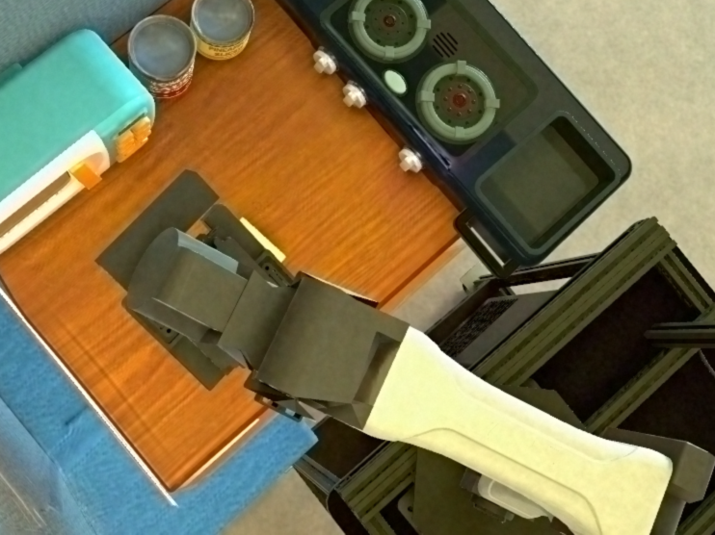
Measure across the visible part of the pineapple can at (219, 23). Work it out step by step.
Actual size: about 6.5 cm
Edge pixels: (190, 23), (253, 23)
Size in the image = 253 - 190 = 63 px
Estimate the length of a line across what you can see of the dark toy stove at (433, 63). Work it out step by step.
Actual size: about 18.3 cm
Edge pixels: (373, 117), (497, 7)
Size in the image = sqrt((497 - 373)^2 + (117 - 7)^2) = 166 px
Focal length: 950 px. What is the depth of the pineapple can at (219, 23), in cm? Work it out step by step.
Distance = focal length * actual size / size in the image = 950 * 6.5 / 63 = 98.0 cm
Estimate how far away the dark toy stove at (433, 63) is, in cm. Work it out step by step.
Distance = focal length * actual size / size in the image = 950 * 18.3 / 166 = 104.7 cm
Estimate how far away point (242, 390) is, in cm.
97.3
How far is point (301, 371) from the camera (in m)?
0.54
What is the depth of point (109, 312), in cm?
96.8
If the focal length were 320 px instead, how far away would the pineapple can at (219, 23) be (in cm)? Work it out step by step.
Distance = focal length * actual size / size in the image = 320 * 6.5 / 63 = 33.0 cm
